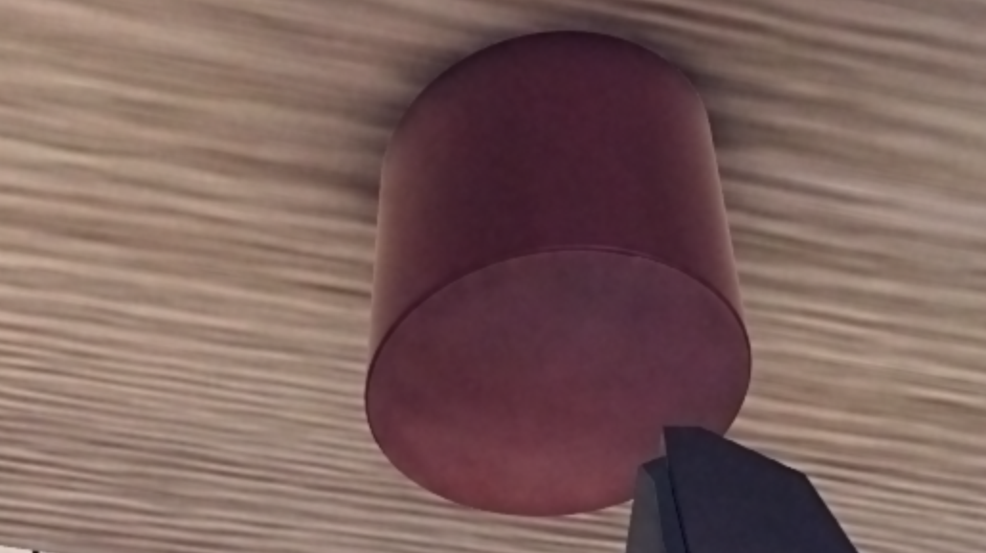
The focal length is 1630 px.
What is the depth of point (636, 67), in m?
0.18
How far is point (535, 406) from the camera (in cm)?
16.9
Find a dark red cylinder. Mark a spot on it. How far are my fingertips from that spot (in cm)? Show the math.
Where the fingertips would meet: pixel (305, 513), depth ≈ 12.9 cm
Dark red cylinder: pixel (525, 190), depth ≈ 16.3 cm
Forward = object depth − fingertip depth = 16.3 − 12.9 = 3.4 cm
Right of the fingertips ≈ 2.0 cm
Down from the fingertips ≈ -2.9 cm
Distance = √(forward² + right² + down²) = √(3.4² + 2.0² + (-2.9)²) = 4.9 cm
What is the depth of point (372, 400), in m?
0.17
